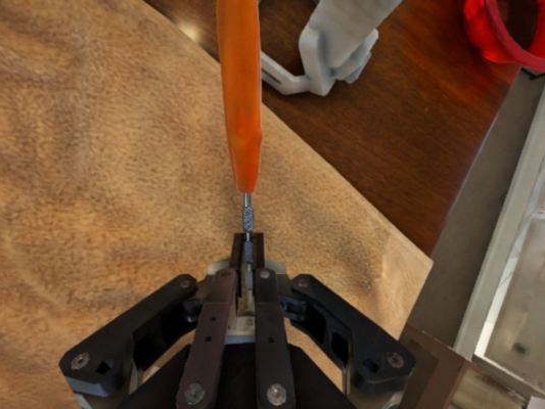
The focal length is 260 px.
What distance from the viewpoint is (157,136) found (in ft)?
0.676

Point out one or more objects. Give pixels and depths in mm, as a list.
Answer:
- light grey plastic gadget (338, 39): 179 mm

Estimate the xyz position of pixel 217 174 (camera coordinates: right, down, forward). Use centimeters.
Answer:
(-4.7, -2.5, 21.7)

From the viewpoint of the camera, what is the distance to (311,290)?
0.410 feet

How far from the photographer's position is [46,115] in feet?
0.611

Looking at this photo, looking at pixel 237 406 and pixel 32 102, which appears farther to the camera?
pixel 32 102

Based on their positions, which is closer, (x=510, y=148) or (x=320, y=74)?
(x=320, y=74)

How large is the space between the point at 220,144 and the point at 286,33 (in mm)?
118

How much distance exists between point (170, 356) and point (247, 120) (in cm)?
20.3

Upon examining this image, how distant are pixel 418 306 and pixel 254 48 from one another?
56.13 inches

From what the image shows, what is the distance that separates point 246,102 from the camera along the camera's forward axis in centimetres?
12.4

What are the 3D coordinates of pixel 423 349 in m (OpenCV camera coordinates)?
(0.701, 0.674, 1.268)

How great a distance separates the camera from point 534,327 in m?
1.082

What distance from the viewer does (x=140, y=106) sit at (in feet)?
0.665

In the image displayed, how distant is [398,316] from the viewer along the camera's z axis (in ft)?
0.891

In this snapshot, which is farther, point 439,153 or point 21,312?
point 439,153

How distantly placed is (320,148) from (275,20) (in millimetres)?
119

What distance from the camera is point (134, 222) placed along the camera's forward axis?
20.6cm
